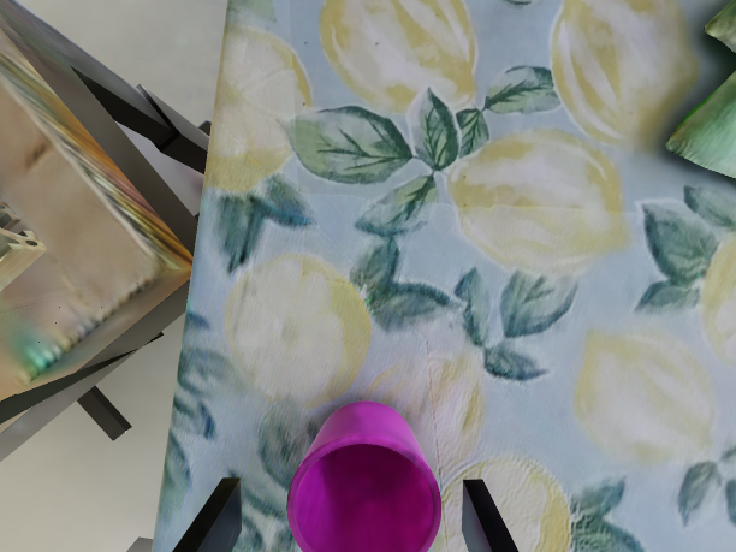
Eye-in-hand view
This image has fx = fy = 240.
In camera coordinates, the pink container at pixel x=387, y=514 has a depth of eleven centimetres.
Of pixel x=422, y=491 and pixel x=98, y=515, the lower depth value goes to pixel x=422, y=491.
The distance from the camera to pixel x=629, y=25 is eleven centimetres.
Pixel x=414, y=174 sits twelve centimetres from the camera.
